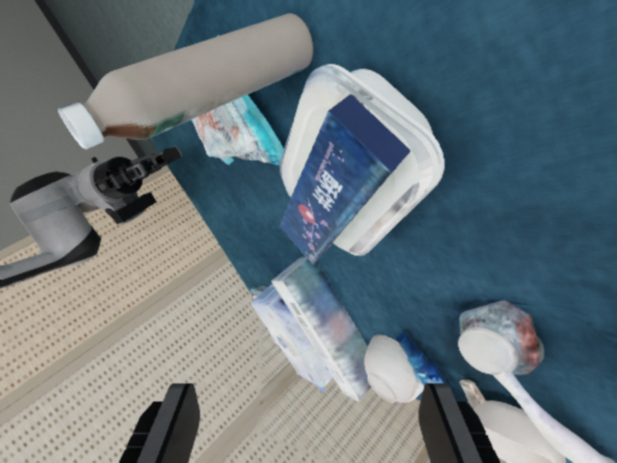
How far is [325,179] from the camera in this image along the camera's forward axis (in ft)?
0.870

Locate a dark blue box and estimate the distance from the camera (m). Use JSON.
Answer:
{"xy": [345, 144], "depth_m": 0.229}

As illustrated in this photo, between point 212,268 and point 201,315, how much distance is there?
0.173 m

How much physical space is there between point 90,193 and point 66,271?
0.651 meters

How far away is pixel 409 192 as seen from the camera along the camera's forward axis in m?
0.249

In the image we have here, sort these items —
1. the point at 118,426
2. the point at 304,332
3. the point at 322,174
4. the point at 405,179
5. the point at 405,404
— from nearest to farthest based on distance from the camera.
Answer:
1. the point at 405,179
2. the point at 322,174
3. the point at 304,332
4. the point at 118,426
5. the point at 405,404

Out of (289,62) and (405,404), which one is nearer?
(289,62)

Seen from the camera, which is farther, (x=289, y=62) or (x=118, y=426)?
(x=118, y=426)

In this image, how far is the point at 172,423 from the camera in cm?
10.1

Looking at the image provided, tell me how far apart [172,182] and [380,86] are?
4.143 ft

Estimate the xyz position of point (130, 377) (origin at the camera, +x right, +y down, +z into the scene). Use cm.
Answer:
(-55.8, 45.9, 106.4)

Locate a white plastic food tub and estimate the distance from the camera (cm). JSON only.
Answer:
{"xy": [374, 80], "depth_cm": 28.8}

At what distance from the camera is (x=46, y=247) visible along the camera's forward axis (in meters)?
0.645

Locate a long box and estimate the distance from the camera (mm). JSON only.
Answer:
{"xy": [322, 315], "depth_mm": 588}

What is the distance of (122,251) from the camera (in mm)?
1215

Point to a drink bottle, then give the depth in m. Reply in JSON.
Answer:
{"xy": [228, 58], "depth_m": 0.285}

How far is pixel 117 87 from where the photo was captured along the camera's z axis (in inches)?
9.57

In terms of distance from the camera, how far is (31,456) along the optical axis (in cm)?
92.8

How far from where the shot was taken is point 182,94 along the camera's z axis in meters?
0.267

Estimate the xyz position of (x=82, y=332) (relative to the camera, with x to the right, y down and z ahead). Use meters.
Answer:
(-0.715, 0.318, 1.073)

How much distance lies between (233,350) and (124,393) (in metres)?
0.345
